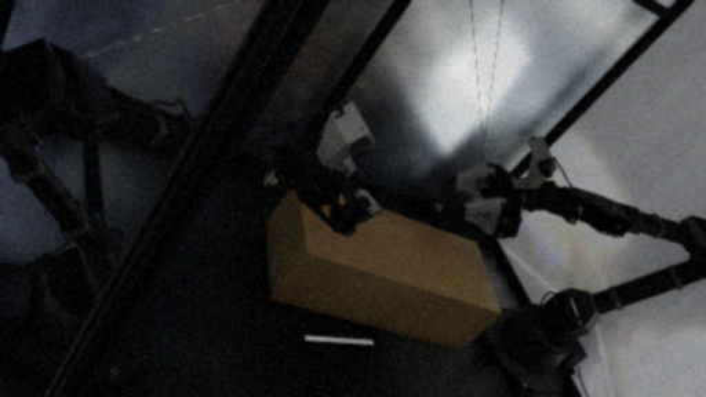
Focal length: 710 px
Input: Checking: how far is the tan box located at (429, 284) from my camera right now? Give it in m. Roughly is fine. Use a full sentence.
Output: The scene depth at the tan box located at (429, 284) is 1.3 meters.
Input: Give the 3D distance separating the spot at (564, 326) and the spot at (513, 294). Give it in m. Roughly is fine. Use a full sentence.
Output: The direct distance between the spot at (564, 326) and the spot at (513, 294) works out to 0.3 meters.
Input: Give me the direct distance from the spot at (199, 374) to the tan box located at (429, 284). Give it in m. Roughly is fine. Use a full sentence.
Output: A string stretched from the spot at (199, 374) to the tan box located at (429, 284) would measure 0.4 meters.
Input: Report the point-to-point distance between the spot at (339, 46) and the spot at (433, 363). Give it in m. Roughly is fine. Use a full sentence.
Output: distance from the spot at (339, 46) to the spot at (433, 363) is roughly 0.6 meters
Input: What's the camera's distance to the spot at (433, 363)? Give it in m. Roughly is fine. Use a full sentence.
Output: The spot at (433, 363) lies at roughly 1.3 meters from the camera.
